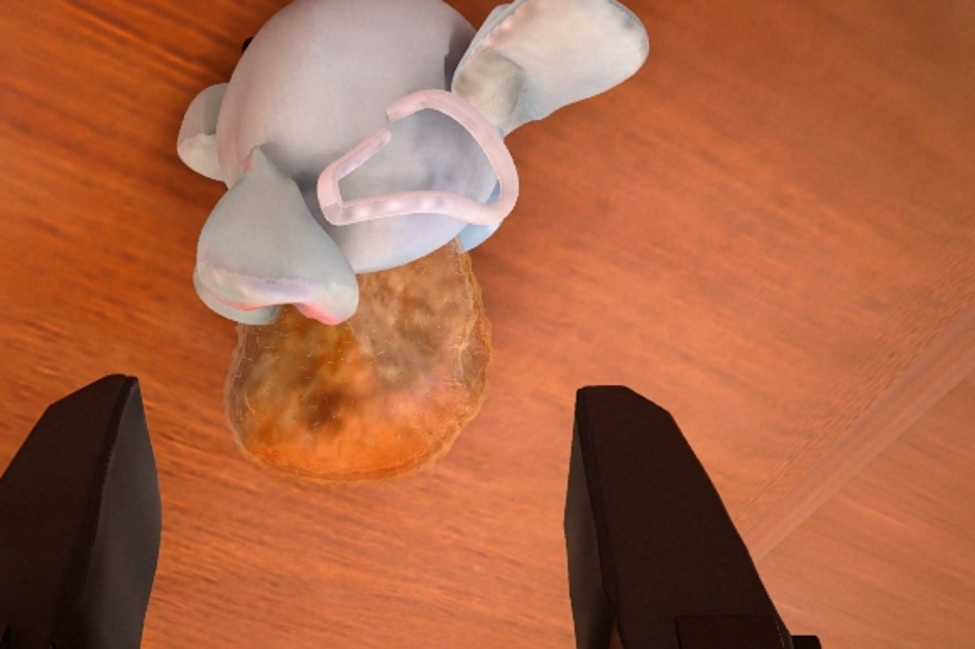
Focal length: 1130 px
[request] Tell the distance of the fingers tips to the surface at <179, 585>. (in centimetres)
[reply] 11.4
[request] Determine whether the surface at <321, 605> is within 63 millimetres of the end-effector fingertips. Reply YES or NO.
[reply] NO
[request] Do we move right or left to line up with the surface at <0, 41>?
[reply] left
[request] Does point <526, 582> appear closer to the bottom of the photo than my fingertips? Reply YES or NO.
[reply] YES
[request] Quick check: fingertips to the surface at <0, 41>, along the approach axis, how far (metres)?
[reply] 0.052
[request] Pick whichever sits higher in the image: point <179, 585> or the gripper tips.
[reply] the gripper tips
